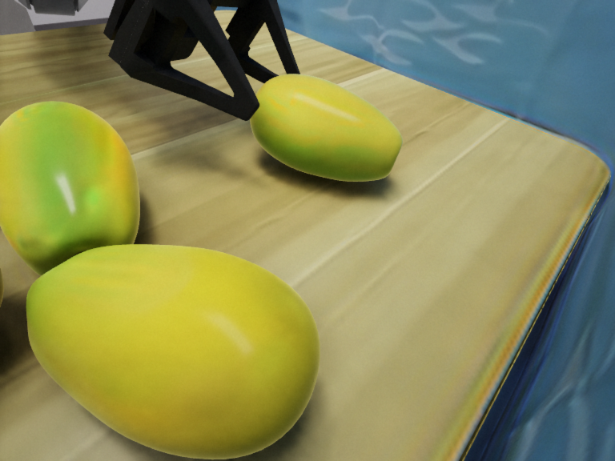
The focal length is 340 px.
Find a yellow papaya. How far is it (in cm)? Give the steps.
Pixel: (300, 130)
Edge pixels: (306, 172), (343, 87)
Size in the image = sqrt((343 - 306)^2 + (172 - 87)^2) = 93 px
Physical size: about 6.3 cm
Distance = focal length * physical size / size in the image = 340 * 6.3 / 93 = 23.0 cm
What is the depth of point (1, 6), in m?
0.62
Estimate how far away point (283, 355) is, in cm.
9.9
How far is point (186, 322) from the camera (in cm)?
9.6
